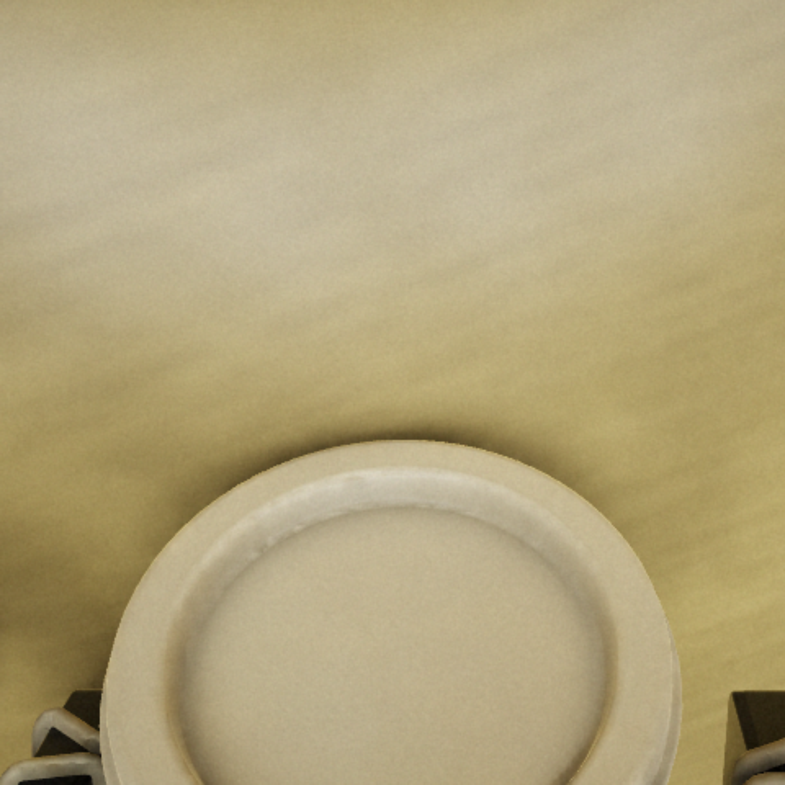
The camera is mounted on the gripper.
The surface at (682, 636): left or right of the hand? Right
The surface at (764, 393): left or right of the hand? Right
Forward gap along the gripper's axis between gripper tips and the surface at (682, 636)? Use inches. About 0.8 inches
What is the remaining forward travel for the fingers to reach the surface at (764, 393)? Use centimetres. About 1.1 centimetres
